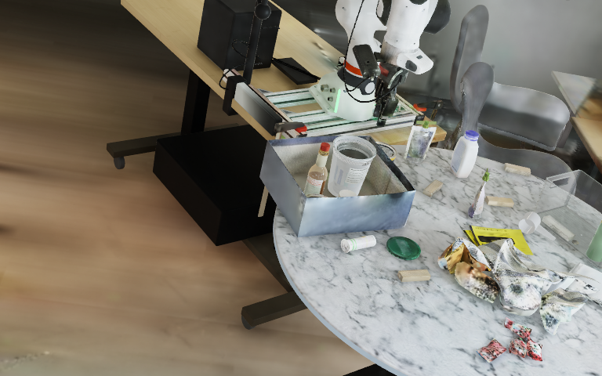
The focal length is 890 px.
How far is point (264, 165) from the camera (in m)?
2.335
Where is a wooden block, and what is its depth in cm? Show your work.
Location: (409, 277)
Opposite edges: (398, 276), (430, 274)
Span in pixels = sqrt((430 - 398)^2 + (276 - 274)^2) = 32 px
True span: about 8.0 cm
Depth = focal length * true span / span in pixels = 890 * 8.0 / 32 = 222.5 cm
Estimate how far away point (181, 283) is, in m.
3.097
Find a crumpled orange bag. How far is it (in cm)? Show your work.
Location: (454, 256)
Opposite edges: (447, 246), (498, 292)
Span in pixels = sqrt((498 - 447)^2 + (292 - 246)^2) = 69 px
True span: about 15.9 cm
Depth = focal length * true span / span in pixels = 890 * 15.9 / 69 = 205.1 cm
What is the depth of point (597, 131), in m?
3.855
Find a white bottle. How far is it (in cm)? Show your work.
Location: (462, 160)
Opposite edges: (457, 177), (469, 141)
Span in pixels = sqrt((469 - 457)^2 + (177 - 141)^2) = 38 px
True span: about 11.4 cm
Depth = focal length * true span / span in pixels = 890 * 11.4 / 38 = 267.0 cm
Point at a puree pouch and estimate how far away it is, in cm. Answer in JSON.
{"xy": [476, 212], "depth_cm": 239.6}
